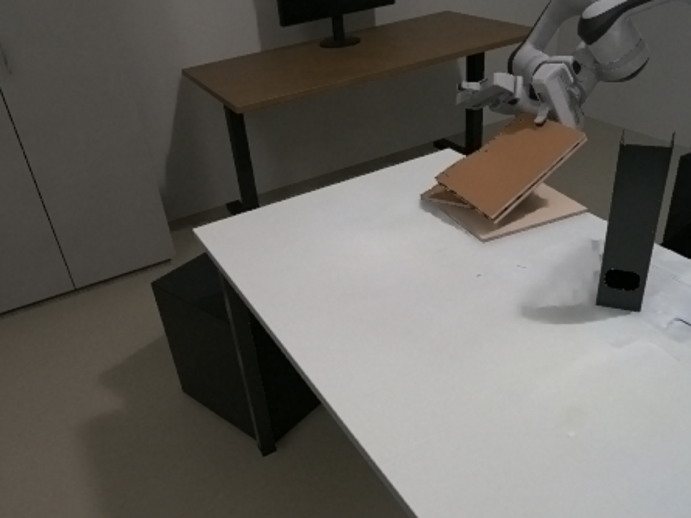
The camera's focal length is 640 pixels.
1.7 metres: is the black book holder seen at (x=638, y=217) farther than that from the camera? Yes or no?
No
Compared with the surface at (x=17, y=366), is the spiral notebook seen at (x=539, y=146) closer to the camera? Yes or no?
Yes
Depth-wise, the surface at (x=72, y=189) or the surface at (x=539, y=163): which comes first? Tell me briefly.
The surface at (x=539, y=163) is the nearer one.
Nearer to camera: the surface at (x=558, y=185), or the surface at (x=288, y=252)? Tell me briefly.
The surface at (x=288, y=252).
Please compare the surface at (x=224, y=89) and the surface at (x=143, y=372) and say which is nearer to the camera. Tell me briefly.
The closer one is the surface at (x=143, y=372).
From the spiral notebook seen at (x=539, y=146), how far is the black book holder seen at (x=638, y=217)? Tell me briefly.
roughly 0.42 metres
